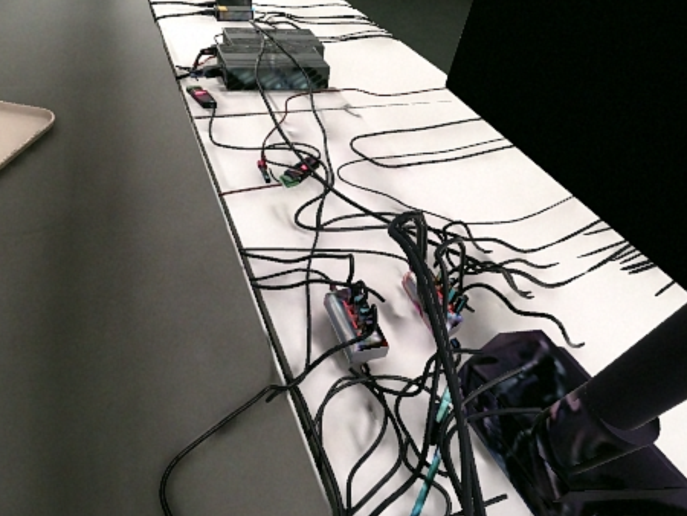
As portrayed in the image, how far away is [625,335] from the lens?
1.784 feet

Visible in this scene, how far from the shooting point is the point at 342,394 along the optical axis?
423mm

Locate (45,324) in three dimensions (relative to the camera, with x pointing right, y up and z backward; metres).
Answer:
(-0.296, -0.065, -0.405)

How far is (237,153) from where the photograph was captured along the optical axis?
704 millimetres

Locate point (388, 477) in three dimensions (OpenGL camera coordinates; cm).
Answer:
(3.9, -18.9, -35.8)

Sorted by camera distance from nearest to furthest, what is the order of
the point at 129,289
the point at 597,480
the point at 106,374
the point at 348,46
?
the point at 597,480 < the point at 106,374 < the point at 129,289 < the point at 348,46

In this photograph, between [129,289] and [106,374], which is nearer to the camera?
[106,374]

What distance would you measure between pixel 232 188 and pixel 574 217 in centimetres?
58.0

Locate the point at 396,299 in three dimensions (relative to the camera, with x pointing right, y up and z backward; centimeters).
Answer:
(6.6, -5.3, -52.5)

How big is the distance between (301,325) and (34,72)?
727mm

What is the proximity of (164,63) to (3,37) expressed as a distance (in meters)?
0.324

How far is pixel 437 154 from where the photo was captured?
80.6 cm

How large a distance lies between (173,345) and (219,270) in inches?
4.18

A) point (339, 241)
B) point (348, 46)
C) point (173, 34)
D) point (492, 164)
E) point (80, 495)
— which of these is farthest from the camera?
point (348, 46)

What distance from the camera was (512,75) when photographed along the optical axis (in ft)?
1.153

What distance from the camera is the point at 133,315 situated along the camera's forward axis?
428mm

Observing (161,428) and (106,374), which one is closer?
(161,428)

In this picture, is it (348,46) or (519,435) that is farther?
(348,46)

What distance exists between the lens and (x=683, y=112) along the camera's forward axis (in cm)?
24.3

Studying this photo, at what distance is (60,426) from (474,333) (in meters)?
0.432

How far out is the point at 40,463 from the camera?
0.324 m

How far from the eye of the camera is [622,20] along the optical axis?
26.5cm

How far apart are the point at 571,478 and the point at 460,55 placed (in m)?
0.389
